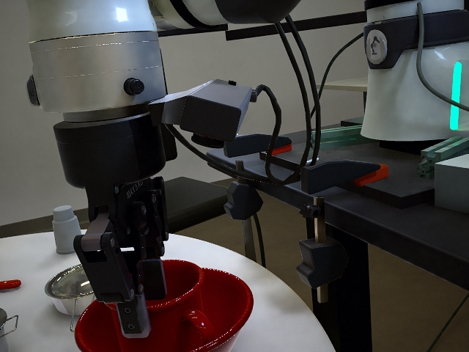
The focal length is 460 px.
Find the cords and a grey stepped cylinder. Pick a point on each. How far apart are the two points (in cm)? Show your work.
Cords: pixel (322, 84), depth ≈ 68.0 cm
Grey stepped cylinder: pixel (63, 215), depth ≈ 71.6 cm
Gap in the image plane ≈ 44.6 cm
Depth gap = 71.6 - 68.0 = 3.6 cm
Total distance = √(gap in the image plane² + depth gap²) = √(44.6² + 3.6²) = 44.7 cm
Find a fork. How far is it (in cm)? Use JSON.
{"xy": [8, 283], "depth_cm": 62.6}
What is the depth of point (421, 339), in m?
1.525
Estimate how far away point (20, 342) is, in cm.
49.8
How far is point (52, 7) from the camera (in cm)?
28.1
